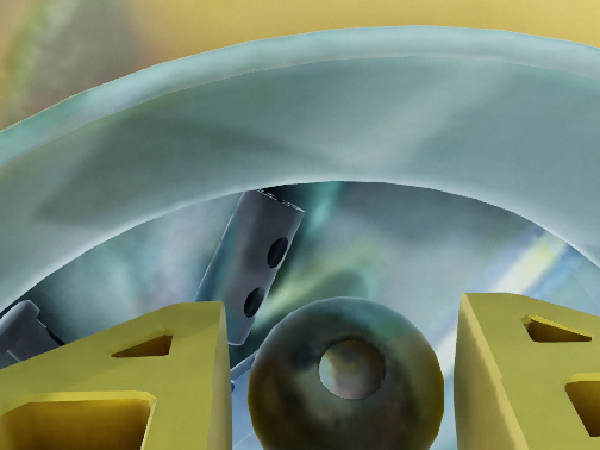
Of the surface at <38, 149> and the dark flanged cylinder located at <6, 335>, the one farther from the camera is the dark flanged cylinder located at <6, 335>.
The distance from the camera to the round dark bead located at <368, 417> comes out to 91 mm.
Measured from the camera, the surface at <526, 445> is 68 mm away.
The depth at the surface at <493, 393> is 82 mm.
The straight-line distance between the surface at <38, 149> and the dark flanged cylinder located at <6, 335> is 52 mm.
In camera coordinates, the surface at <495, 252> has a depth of 144 mm.
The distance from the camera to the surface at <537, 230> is 145 mm.
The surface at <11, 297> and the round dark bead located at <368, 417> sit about 36 mm from each other.
